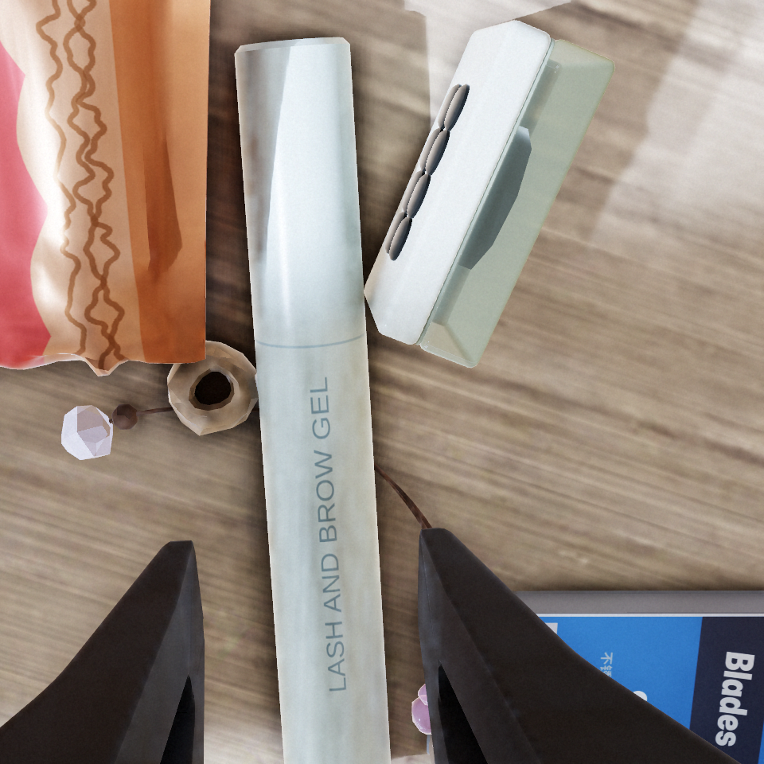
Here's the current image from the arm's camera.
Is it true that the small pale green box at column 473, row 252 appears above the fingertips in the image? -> yes
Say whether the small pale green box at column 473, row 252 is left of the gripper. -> no
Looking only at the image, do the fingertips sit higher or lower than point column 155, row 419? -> lower
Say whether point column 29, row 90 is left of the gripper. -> yes
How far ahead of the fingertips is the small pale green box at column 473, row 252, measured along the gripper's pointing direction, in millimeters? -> 21 millimeters
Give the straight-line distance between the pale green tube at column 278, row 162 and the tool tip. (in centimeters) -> 5.0 centimeters
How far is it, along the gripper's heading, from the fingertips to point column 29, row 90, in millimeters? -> 24 millimeters
